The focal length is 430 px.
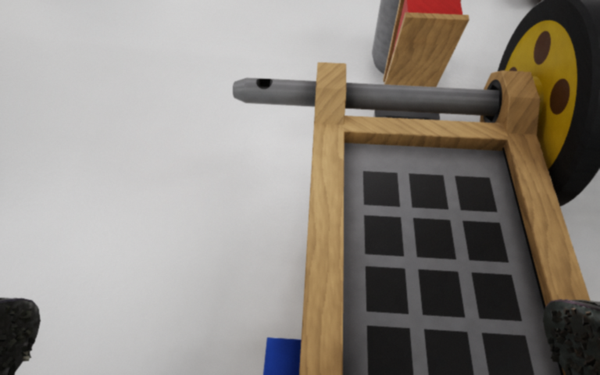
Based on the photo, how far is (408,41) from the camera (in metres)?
0.233

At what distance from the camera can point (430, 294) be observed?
0.126m

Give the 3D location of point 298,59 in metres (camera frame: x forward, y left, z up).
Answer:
(0.304, 0.001, 0.090)

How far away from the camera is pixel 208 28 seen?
0.325m

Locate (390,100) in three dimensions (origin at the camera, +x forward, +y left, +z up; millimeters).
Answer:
(165, -35, 33)

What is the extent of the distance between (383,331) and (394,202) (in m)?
0.043

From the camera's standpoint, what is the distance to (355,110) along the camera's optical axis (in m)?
0.276

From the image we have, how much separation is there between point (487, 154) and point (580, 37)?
0.046 meters

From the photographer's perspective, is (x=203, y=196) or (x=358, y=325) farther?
(x=203, y=196)

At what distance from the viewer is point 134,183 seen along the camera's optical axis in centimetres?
24.2

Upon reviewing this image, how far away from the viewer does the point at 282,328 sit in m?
0.196

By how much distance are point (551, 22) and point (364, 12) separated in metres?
0.203

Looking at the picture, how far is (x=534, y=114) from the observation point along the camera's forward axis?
6.05 inches

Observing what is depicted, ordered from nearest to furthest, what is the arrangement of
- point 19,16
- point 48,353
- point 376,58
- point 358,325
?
point 358,325
point 48,353
point 376,58
point 19,16

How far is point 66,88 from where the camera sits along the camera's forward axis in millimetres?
286

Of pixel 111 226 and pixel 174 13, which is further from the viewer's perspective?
pixel 174 13

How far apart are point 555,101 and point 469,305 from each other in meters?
0.079
